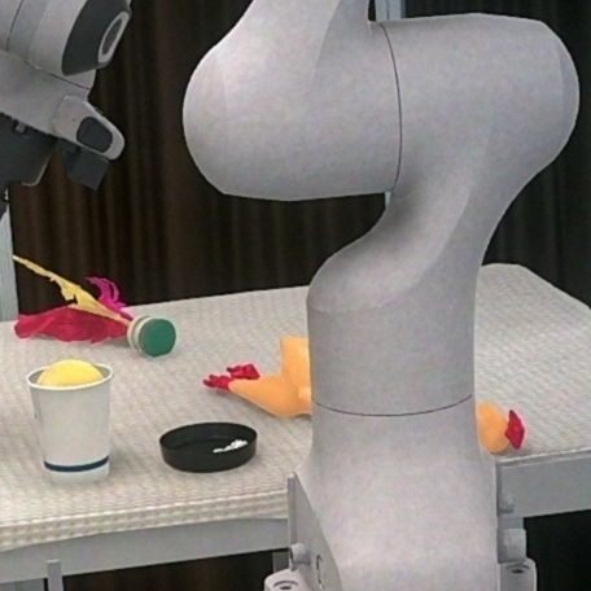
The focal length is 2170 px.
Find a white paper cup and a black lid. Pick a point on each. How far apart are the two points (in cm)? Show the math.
White paper cup: pixel (82, 446), depth: about 176.7 cm
Black lid: pixel (196, 456), depth: about 177.5 cm
Offset across the image: about 9.3 cm
Depth offset = 177.5 - 176.7 = 0.8 cm
Straight-line distance = sqrt(offset across the image^2 + depth offset^2) = sqrt(9.3^2 + 0.8^2) = 9.3 cm
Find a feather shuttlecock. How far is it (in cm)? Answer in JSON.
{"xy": [64, 322], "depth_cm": 221.1}
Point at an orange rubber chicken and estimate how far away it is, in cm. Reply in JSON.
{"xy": [279, 397], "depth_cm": 190.8}
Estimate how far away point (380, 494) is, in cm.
140.0
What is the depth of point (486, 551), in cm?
138.0
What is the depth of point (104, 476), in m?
1.79
